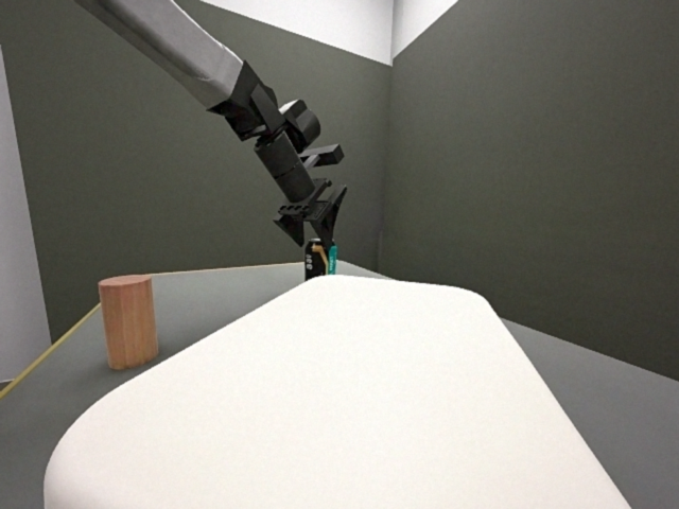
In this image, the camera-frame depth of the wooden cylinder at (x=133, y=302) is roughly twenty-six centimetres.
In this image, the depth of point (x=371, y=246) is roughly one hundred ninety-five centimetres.
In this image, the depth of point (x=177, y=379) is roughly twelve centimetres.
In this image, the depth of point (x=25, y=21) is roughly one hundred four centimetres.
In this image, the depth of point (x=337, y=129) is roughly one hundred sixty-eight centimetres.
